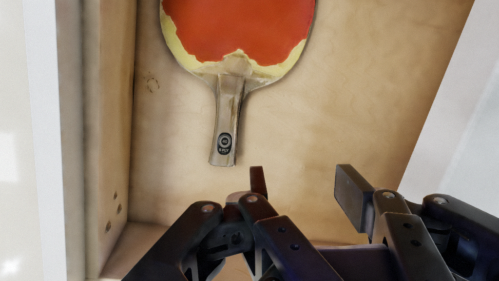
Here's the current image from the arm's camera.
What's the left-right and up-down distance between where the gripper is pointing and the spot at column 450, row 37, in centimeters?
19.8 cm right / 8.7 cm up
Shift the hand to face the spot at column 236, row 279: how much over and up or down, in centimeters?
4.0 cm left / 16.6 cm down
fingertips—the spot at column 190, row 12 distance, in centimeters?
19.9 cm
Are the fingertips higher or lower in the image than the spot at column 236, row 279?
higher
